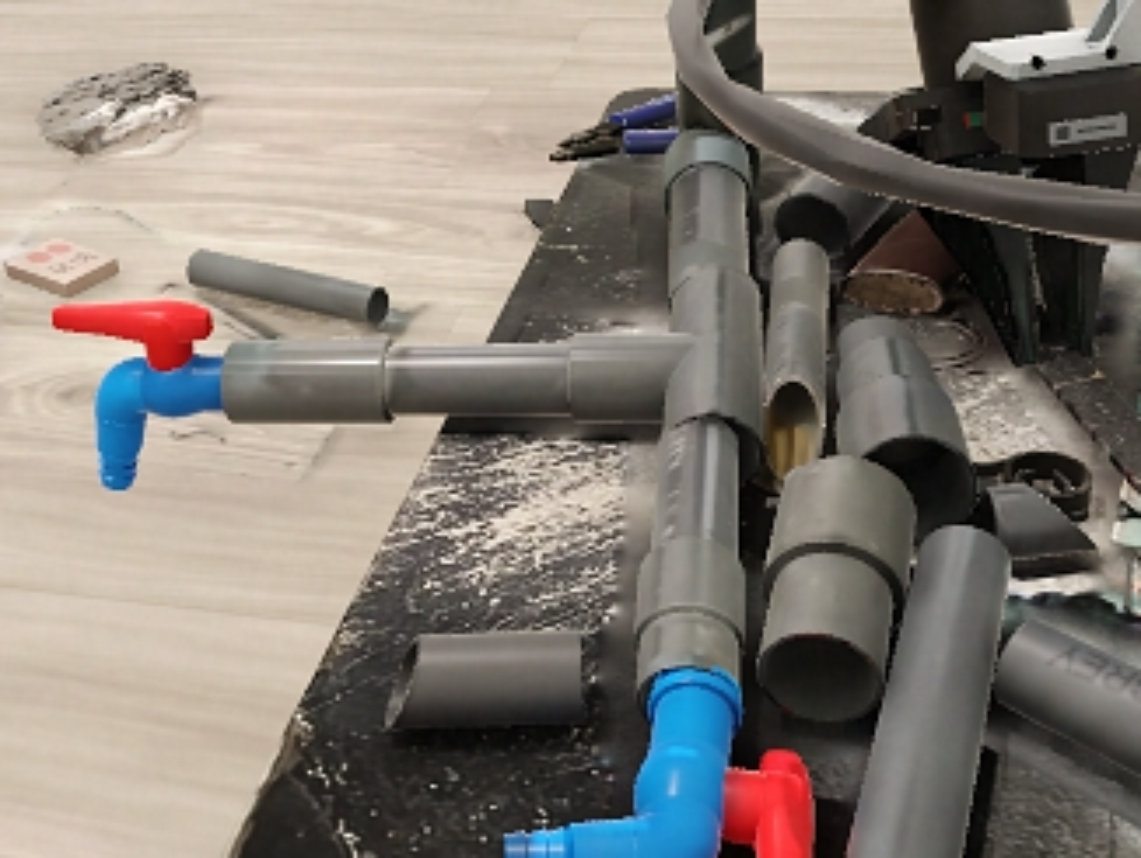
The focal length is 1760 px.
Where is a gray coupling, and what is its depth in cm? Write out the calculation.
Location: (831, 569)
Edges: (763, 581), (906, 599)
Size in the image = √((906 - 763)² + (599 - 581)²) = 144 px
Actual size ≈ 4.1 cm
Depth = focal length · actual size / size in the image = 1760 · 4.1 / 144 = 50.1 cm
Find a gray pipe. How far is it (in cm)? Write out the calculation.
Location: (918, 835)
Edges: (875, 741), (979, 760)
Size in the image = √((979 - 875)² + (760 - 741)²) = 106 px
Actual size ≈ 2.7 cm
Depth = focal length · actual size / size in the image = 1760 · 2.7 / 106 = 44.8 cm
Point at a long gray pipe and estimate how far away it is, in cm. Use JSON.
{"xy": [1125, 730], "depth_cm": 46.3}
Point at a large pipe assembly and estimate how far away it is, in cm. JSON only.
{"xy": [348, 379], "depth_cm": 65.5}
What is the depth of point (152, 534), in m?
1.081
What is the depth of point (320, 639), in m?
0.975
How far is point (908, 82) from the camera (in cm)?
157.7
